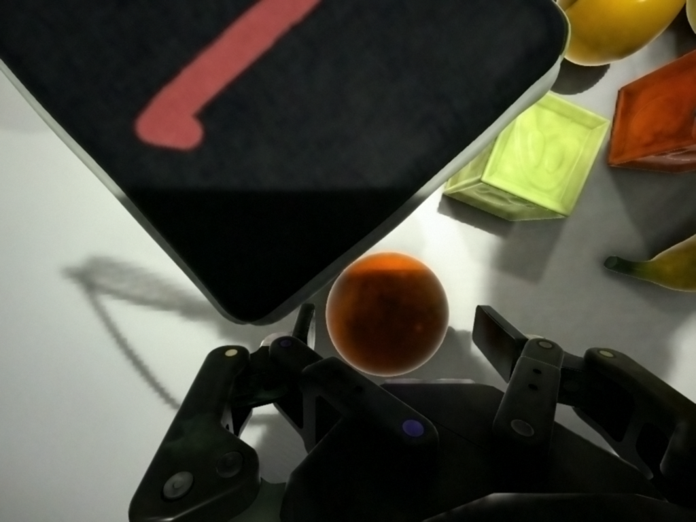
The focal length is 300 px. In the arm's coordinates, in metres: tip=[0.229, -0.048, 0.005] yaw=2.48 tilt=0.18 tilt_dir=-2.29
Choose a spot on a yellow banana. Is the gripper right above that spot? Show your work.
Yellow banana: pixel (679, 266)
Spot straight below the gripper: (380, 294)
Offset right in the picture ≈ 0.191 m
Offset up in the picture ≈ 0.027 m
Picture right, in the arm's axes = (cos(yaw), sin(yaw)) = (cos(2.48), sin(2.48)) = (-0.789, 0.614)
Picture up, in the arm's axes = (-sin(yaw), cos(yaw)) = (-0.614, -0.789)
Move = offset right × picture right + offset up × picture up = 0.191 × (-0.789, 0.614) + 0.027 × (-0.614, -0.789) = (-0.167, 0.096) m
Goal = tip + move = (0.229, -0.048) + (-0.167, 0.096) = (0.062, 0.048) m
Length of the move = √((-0.167)² + 0.096²) = 0.193 m
Lined up (within 0.02 m)? 0.193 ≥ 0.02, so no
